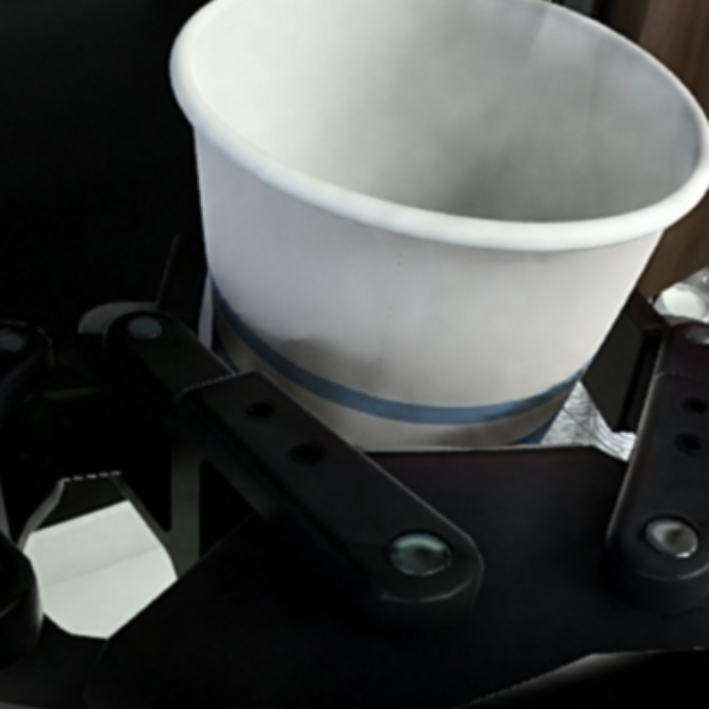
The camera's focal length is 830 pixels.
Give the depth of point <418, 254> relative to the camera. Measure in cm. About 9.7 centimeters from the camera.
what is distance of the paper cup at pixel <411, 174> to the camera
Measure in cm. Depth: 17.7 centimeters.
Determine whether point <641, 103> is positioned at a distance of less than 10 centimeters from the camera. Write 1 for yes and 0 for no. 0
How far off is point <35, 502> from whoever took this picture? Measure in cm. It's roughly 11.2 centimeters from the lens.
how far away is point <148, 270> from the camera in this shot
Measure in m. Roughly 0.279 meters.
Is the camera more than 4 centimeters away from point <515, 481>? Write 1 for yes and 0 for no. 1
